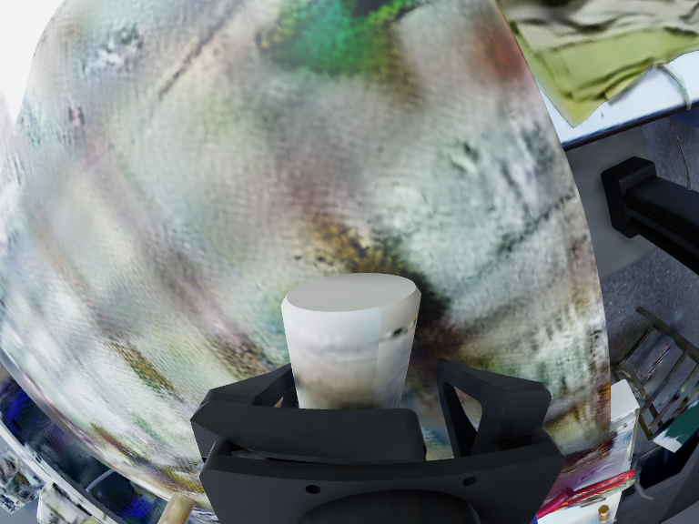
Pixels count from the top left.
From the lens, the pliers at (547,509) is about 8.3 in away.
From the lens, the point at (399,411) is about 3.6 in away.
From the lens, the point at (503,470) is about 2.7 in away.
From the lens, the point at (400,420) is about 3.5 in away.
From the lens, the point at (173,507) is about 12.5 in away.
